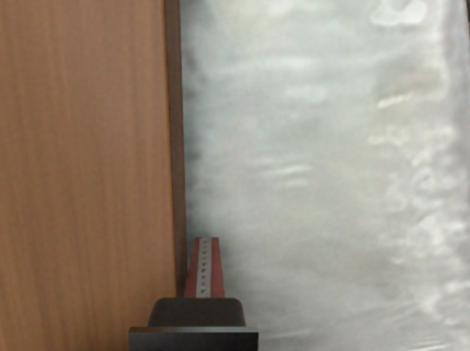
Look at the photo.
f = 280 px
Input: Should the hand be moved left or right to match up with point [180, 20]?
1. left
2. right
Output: 1. left
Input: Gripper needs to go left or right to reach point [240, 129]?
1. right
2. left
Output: 1. right
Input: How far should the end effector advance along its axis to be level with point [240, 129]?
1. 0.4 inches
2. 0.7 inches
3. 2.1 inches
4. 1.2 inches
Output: 4. 1.2 inches
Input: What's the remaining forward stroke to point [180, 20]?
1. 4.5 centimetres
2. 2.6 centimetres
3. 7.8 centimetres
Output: 1. 4.5 centimetres
